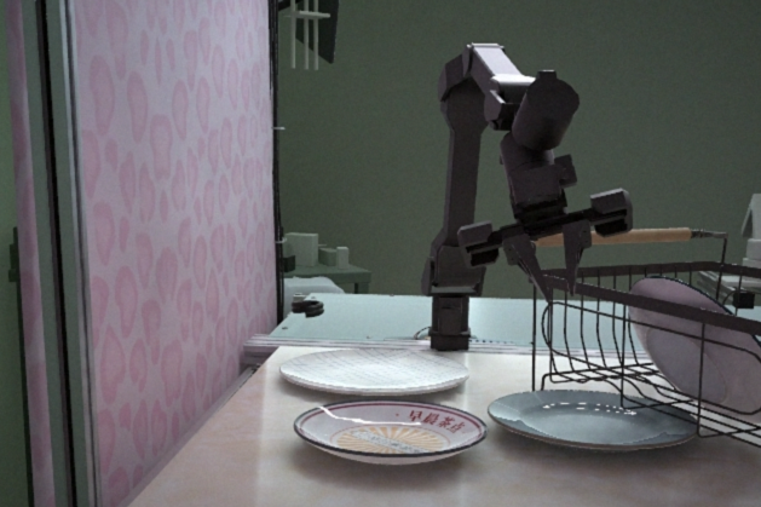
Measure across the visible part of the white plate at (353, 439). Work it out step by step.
Actual size ≈ 19.6 cm
Edge pixels: (295, 431), (487, 431)
Apparent size = 487 - 295 = 192 px
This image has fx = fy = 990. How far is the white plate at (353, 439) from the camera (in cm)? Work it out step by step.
Depth = focal length * actual size / apparent size = 990 * 19.6 / 192 = 101.1 cm
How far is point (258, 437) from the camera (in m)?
1.07
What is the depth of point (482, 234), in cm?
108.0
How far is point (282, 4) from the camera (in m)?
1.78
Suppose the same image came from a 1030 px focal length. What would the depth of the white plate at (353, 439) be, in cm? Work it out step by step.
Depth = focal length * actual size / apparent size = 1030 * 19.6 / 192 = 105.1 cm
